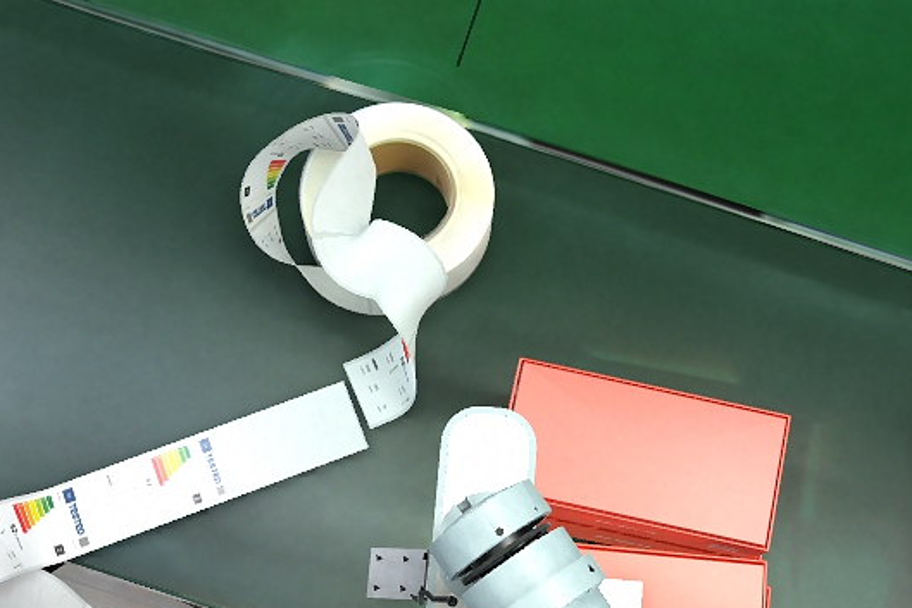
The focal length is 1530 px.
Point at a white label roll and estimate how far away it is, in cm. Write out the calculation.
Pixel: (390, 143)
Edge pixels: (315, 290), (493, 180)
Span in pixels = sqrt((493 - 315)^2 + (290 - 180)^2) = 209 px
Physical span ≈ 15.1 cm
Depth = focal length * physical span / span in pixels = 1530 * 15.1 / 209 = 110.5 cm
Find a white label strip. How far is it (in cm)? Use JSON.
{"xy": [299, 424], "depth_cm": 108.5}
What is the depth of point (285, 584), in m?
1.059
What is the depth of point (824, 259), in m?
1.150
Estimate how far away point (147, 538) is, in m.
1.062
